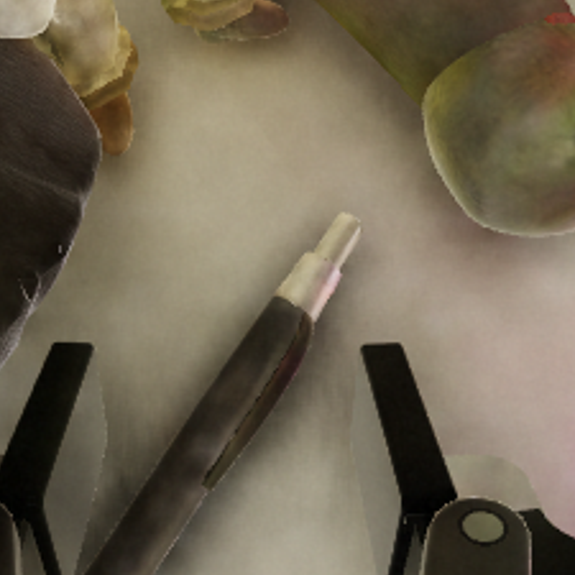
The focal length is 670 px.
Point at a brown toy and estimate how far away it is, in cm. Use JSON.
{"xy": [558, 108], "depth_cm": 10.3}
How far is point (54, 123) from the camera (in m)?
0.106
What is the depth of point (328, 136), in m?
0.150
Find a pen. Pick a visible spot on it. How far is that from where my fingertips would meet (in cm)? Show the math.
Where the fingertips would meet: pixel (227, 390), depth ≈ 11.3 cm
Pen: pixel (205, 466), depth ≈ 11.6 cm
Forward = object depth - fingertip depth = 11.6 - 11.3 = 0.3 cm
Right of the fingertips ≈ -0.4 cm
Down from the fingertips ≈ 1.6 cm
Distance = sqrt(forward^2 + right^2 + down^2) = sqrt(0.3^2 + (-0.4)^2 + 1.6^2) = 1.7 cm
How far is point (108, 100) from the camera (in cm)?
14.0
